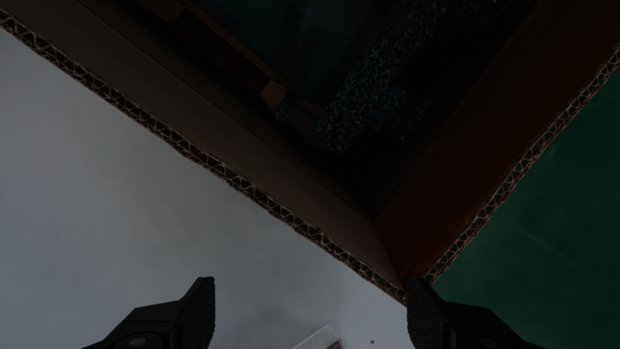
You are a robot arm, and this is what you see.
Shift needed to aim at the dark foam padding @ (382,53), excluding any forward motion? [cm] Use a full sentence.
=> To point right at the dark foam padding @ (382,53), I need to shift 5.5 centimetres right and 12.1 centimetres up.
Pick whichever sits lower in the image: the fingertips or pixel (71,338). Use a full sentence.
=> In the image, pixel (71,338) appears lower than the fingertips.
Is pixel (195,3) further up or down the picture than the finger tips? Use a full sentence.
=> Pixel (195,3) is further up in the picture.
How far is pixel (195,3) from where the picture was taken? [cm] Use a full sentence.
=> The distance from the camera to pixel (195,3) is 35.8 centimetres.
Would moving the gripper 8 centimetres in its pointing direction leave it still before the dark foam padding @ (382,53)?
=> Yes.
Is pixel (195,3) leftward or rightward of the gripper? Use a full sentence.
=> In the photo, pixel (195,3) is found to the left of the gripper.
